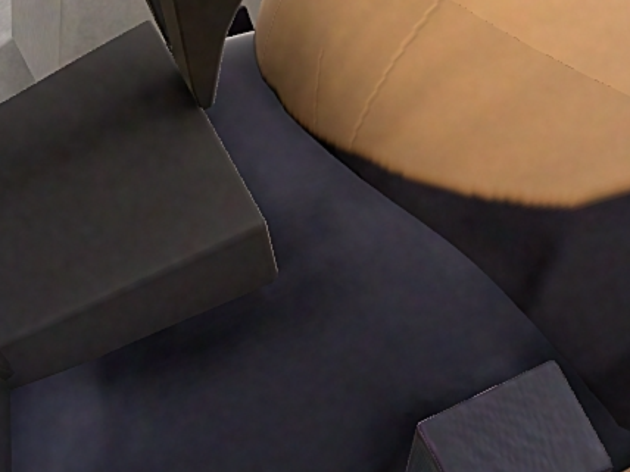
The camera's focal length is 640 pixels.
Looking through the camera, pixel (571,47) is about 10.1 cm away.
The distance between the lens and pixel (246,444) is 10.7 cm.
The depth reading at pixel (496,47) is 10.4 cm.
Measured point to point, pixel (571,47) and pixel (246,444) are 8.1 cm apart.
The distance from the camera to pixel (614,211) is 10.5 cm.
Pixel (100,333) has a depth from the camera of 10.6 cm.
